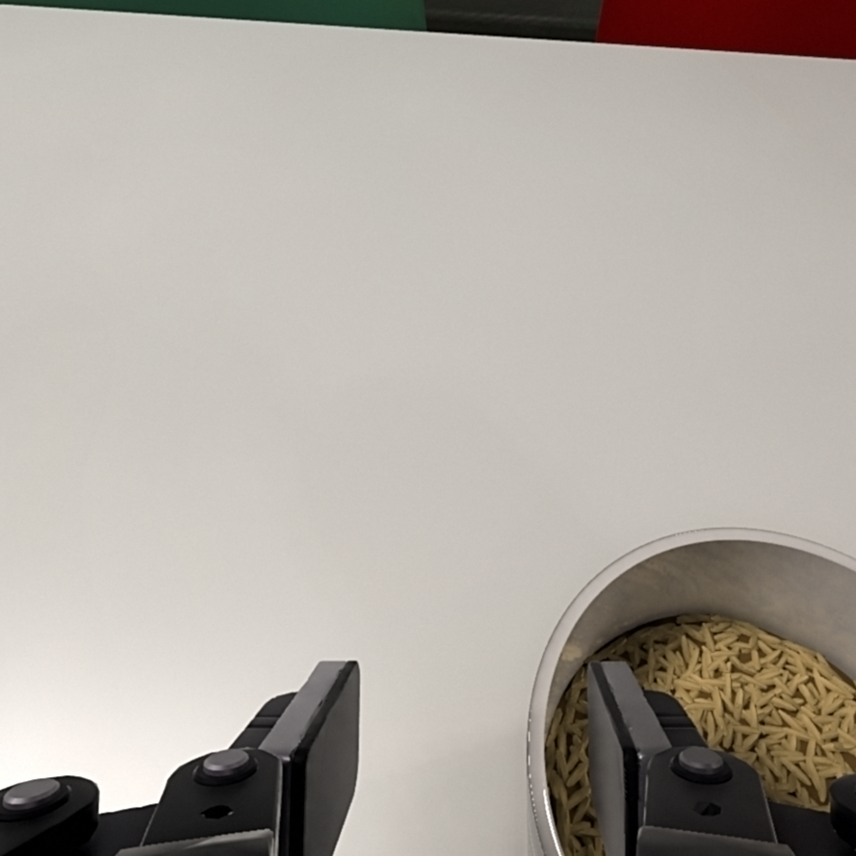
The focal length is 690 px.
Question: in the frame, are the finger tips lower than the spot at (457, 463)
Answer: Yes.

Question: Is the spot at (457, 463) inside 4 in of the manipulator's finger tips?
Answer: No.

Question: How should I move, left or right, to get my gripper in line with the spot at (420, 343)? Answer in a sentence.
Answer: With the gripper as reference, the spot at (420, 343) sits to the left.

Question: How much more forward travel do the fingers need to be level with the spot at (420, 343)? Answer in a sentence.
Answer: The fingertips would come level with the spot at (420, 343) after a forward move of 19.0 cm.

